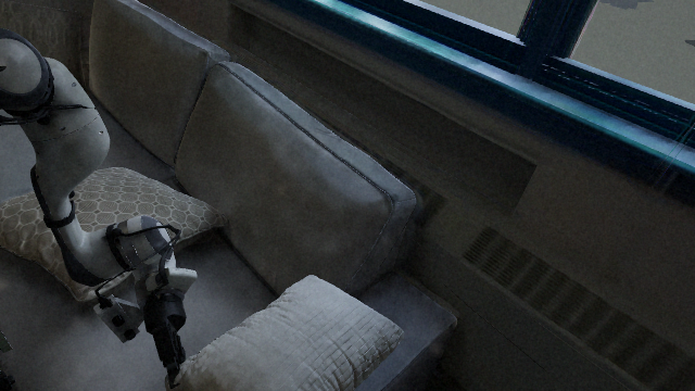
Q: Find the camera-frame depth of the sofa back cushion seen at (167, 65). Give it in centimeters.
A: 163.8
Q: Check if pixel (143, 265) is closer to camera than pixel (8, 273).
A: yes
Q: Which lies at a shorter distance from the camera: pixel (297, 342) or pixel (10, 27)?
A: pixel (297, 342)
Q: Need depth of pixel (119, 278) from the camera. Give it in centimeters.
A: 108.4
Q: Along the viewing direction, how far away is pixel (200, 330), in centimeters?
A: 111.5
